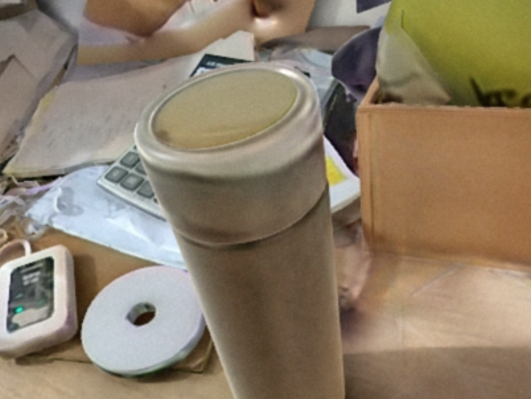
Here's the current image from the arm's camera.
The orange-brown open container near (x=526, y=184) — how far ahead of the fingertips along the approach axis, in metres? 0.148
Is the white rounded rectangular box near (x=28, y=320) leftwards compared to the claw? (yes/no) Yes.
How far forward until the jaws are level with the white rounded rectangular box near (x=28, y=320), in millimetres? 206
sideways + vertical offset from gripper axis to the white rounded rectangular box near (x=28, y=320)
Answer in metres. 0.122 left; 0.090 down
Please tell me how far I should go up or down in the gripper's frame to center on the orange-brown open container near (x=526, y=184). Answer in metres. 0.023 up
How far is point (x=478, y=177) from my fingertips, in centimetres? 22.5
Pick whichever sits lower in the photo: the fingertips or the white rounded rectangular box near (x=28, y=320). The fingertips.
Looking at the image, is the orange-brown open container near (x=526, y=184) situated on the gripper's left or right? right
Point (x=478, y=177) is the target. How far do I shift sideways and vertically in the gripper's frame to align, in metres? 0.158 right; 0.024 up
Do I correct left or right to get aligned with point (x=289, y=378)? right
